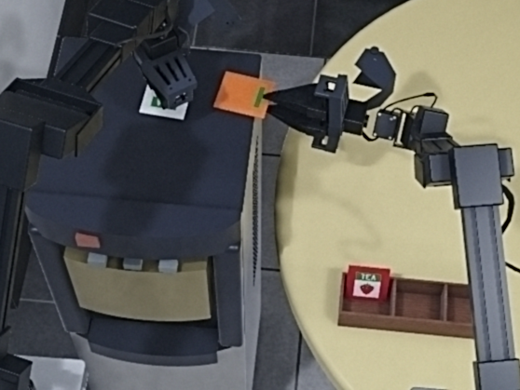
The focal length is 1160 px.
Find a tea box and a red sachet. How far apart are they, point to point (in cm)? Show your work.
Tea box: at (403, 302), depth ~ 179.5 cm
Red sachet: at (373, 278), depth ~ 175.7 cm
Gap across the image ~ 6.3 cm
Depth gap = 179.5 - 175.7 = 3.8 cm
Distance = sqrt(gap across the image**2 + depth gap**2) = sqrt(6.3**2 + 3.8**2) = 7.4 cm
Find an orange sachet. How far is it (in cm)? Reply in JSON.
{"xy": [239, 96], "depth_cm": 168.0}
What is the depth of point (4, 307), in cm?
121.5
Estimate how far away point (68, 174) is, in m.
1.607
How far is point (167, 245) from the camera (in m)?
1.571
